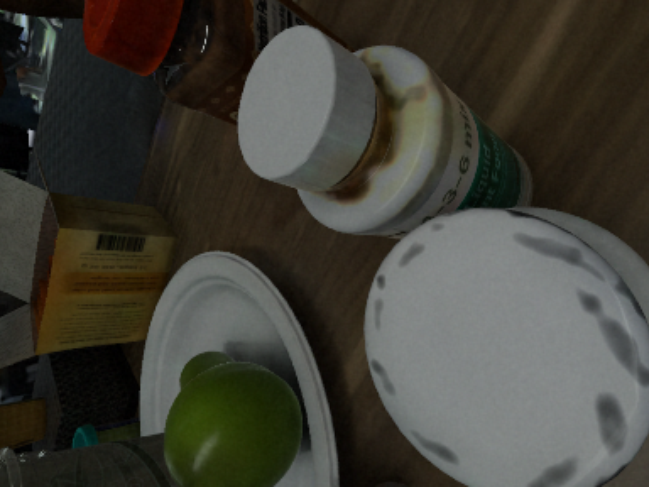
Q: I want to know how far the green pear seen at 237,430 is from the camera.
A: 6 inches
Q: Checking: how far is the point at 616,54 from the green pear seen at 237,430?
A: 8 inches
Q: Identify whichever of the point at 612,139 and the point at 479,105 lies farther from the camera.
A: The point at 479,105
Q: Give me the range from the camera to the point at 321,112.
A: 2 inches
Q: Which is the far one, the point at 644,200 or the point at 115,366?
A: The point at 115,366
